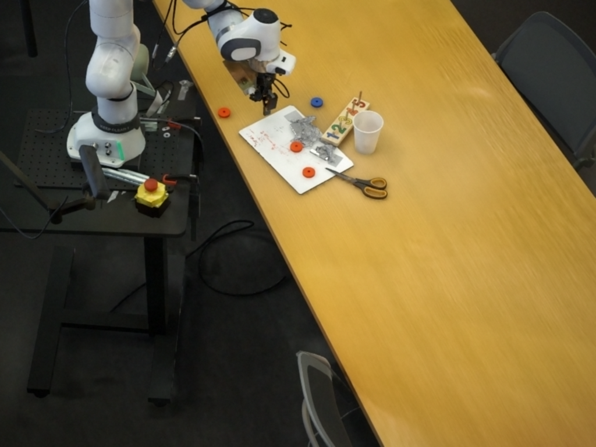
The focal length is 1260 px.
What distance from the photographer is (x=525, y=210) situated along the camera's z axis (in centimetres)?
357.7

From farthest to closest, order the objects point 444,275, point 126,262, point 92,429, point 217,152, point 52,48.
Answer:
1. point 52,48
2. point 217,152
3. point 126,262
4. point 92,429
5. point 444,275

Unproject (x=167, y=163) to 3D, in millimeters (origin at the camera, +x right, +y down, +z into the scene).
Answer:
(-381, -174, 3683)

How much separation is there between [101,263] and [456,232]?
5.360ft

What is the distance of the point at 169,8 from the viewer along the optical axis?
321.3 centimetres

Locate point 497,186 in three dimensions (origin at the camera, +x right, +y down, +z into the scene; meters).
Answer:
(0.573, -0.106, 3.631)

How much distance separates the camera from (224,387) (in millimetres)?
4332

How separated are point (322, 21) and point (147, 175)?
0.833 metres

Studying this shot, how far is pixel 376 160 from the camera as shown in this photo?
3678mm

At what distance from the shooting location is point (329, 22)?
4.056 m

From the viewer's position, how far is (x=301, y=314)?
14.910 ft

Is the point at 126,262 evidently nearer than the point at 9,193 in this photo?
No

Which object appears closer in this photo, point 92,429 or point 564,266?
point 564,266

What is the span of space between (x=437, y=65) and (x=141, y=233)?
3.611 feet

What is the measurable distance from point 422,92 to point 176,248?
128.9cm

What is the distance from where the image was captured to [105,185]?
3080mm

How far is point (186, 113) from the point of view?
12.575 feet
